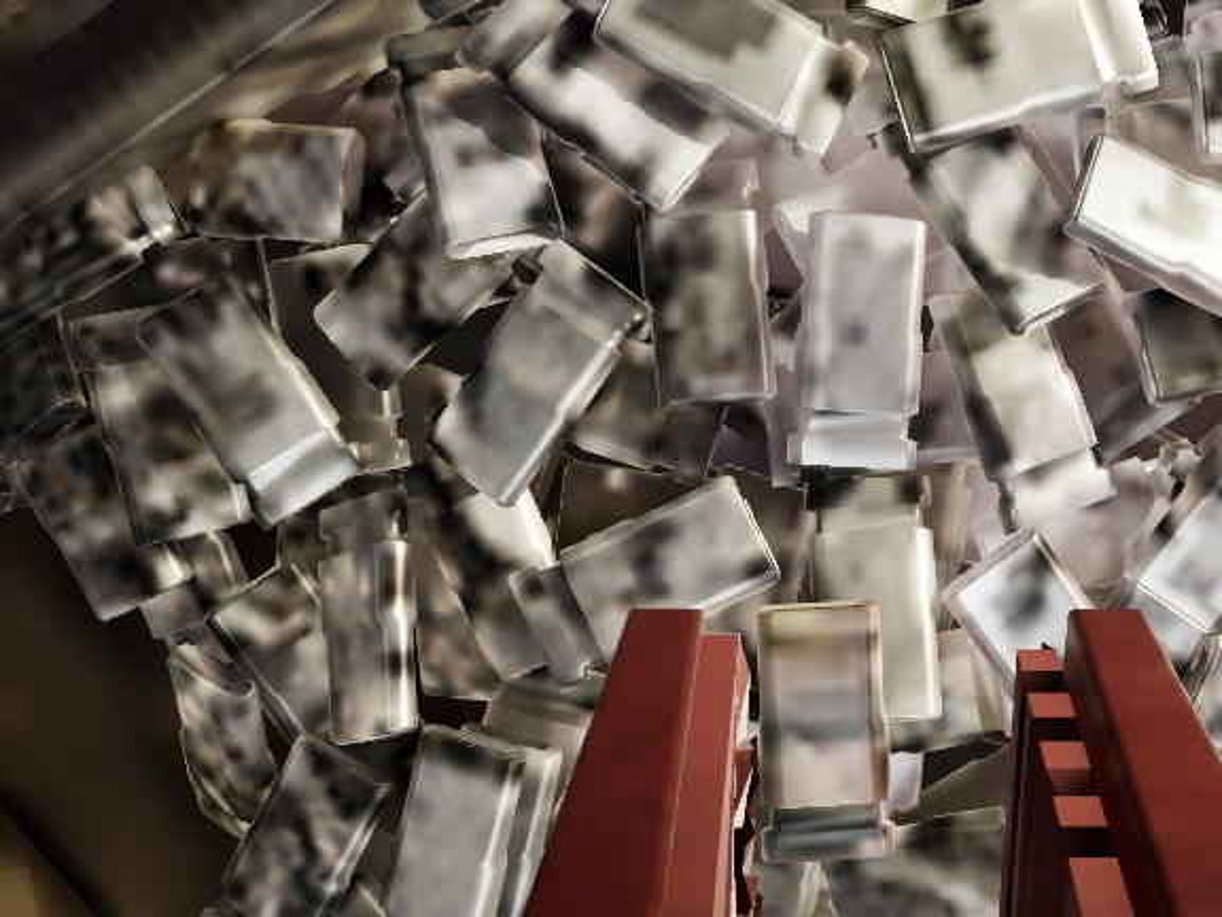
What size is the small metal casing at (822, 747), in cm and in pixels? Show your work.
Actual size: about 1.7 cm
Edge pixels: (815, 603), (829, 859)
Size in pixels = sqrt((829 - 815)^2 + (859 - 603)^2) = 256 px
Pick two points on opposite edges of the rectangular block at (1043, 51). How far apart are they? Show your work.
Actual size: about 1.7 cm
Edge pixels: (891, 95), (1143, 23)
Size in pixels = sqrt((1143 - 891)^2 + (95 - 23)^2) = 262 px
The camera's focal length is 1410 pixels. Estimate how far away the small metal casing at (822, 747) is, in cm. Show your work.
Depth = focal length * actual size / size in pixels = 1410 * 1.7 / 256 = 9.4 cm
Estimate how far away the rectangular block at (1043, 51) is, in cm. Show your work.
Depth = focal length * actual size / size in pixels = 1410 * 1.7 / 262 = 9.1 cm
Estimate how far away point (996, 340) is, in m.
0.10
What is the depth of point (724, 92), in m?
0.09
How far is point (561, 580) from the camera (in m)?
0.10
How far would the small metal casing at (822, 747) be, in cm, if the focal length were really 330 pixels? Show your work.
Depth = focal length * actual size / size in pixels = 330 * 1.7 / 256 = 2.2 cm
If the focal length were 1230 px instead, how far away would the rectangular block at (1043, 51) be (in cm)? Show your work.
Depth = focal length * actual size / size in pixels = 1230 * 1.7 / 262 = 8.0 cm
